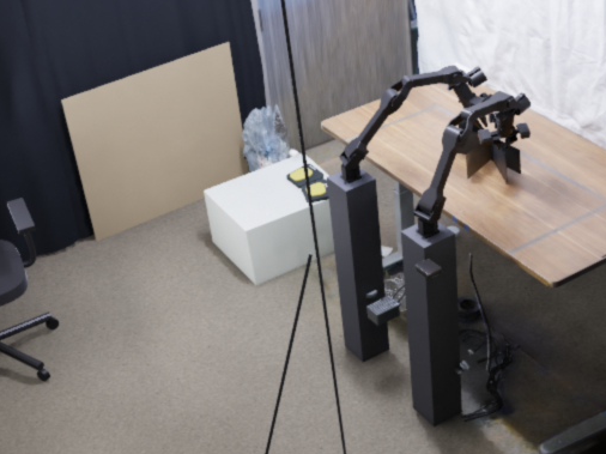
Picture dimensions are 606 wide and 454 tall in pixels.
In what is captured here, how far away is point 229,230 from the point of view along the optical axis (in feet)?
18.02

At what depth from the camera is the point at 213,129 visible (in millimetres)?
6004

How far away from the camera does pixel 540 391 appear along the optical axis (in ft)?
15.23

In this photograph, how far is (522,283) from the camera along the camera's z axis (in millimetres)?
5247

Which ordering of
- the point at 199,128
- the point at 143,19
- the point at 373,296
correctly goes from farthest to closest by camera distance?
the point at 199,128 → the point at 143,19 → the point at 373,296

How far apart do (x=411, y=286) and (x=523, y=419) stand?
0.76 metres

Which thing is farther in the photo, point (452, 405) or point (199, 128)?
point (199, 128)

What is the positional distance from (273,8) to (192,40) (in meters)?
0.51

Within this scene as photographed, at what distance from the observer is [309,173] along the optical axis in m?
5.60

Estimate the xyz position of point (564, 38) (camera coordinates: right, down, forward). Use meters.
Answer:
(1.019, -0.732, 4.452)

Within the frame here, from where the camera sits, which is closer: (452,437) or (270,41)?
(452,437)

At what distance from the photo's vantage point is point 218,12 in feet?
18.85

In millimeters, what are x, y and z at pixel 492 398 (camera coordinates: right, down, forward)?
(770, 695, 4637)

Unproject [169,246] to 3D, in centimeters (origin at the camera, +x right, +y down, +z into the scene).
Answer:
(-67.8, 9.7, 580.7)

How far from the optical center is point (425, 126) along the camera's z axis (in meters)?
4.78

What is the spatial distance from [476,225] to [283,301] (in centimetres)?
143.4

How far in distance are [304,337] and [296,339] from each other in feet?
0.13

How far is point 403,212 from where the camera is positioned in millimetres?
5324

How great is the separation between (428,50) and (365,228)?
1123 millimetres

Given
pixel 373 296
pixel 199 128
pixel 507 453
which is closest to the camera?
pixel 507 453

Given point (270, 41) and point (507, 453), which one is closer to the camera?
point (507, 453)

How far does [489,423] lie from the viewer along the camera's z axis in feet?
14.83

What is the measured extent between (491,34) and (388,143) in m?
0.67
